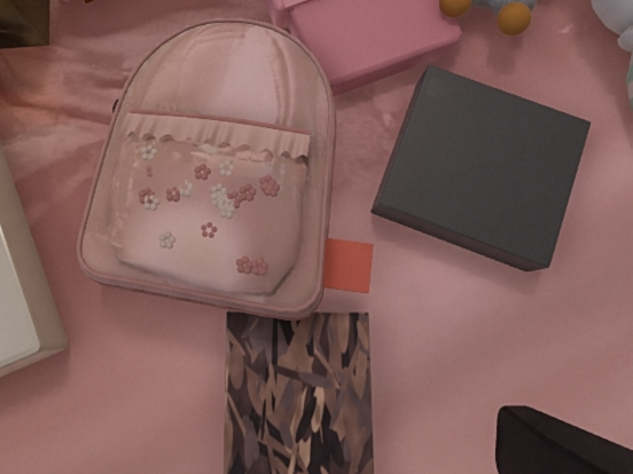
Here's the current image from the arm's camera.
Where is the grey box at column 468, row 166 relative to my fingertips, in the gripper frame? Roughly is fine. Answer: It's 0.09 meters to the right, 0.03 meters up and 0.15 meters forward.
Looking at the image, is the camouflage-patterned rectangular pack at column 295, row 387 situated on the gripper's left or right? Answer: Hmm, right.
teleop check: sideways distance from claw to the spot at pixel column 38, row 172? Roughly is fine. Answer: 0.10 meters to the left, roughly.
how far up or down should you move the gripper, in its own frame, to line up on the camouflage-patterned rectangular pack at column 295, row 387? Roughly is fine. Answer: You'd move 0.05 meters down.
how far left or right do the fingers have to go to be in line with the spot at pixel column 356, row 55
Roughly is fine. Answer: Should be 0.04 meters to the right.
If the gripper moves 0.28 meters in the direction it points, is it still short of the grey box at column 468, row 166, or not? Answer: No
